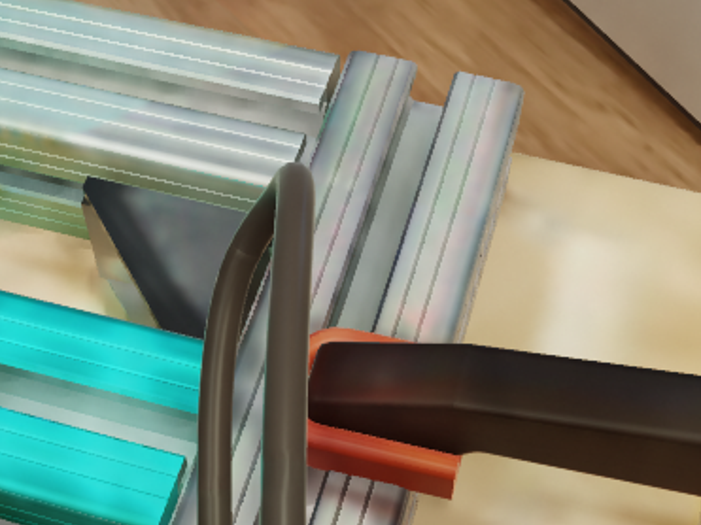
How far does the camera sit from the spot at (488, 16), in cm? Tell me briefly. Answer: Somewhere near 133.9 cm.
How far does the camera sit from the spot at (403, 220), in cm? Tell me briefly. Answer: Somewhere near 29.7 cm.
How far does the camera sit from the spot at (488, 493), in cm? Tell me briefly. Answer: Somewhere near 29.1 cm.
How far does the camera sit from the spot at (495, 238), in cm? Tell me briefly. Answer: Somewhere near 32.5 cm.
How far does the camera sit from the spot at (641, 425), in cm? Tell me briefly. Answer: Somewhere near 22.8 cm.
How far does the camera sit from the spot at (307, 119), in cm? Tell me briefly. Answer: Somewhere near 31.0 cm.
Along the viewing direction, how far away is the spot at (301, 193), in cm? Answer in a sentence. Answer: Its depth is about 19.2 cm.
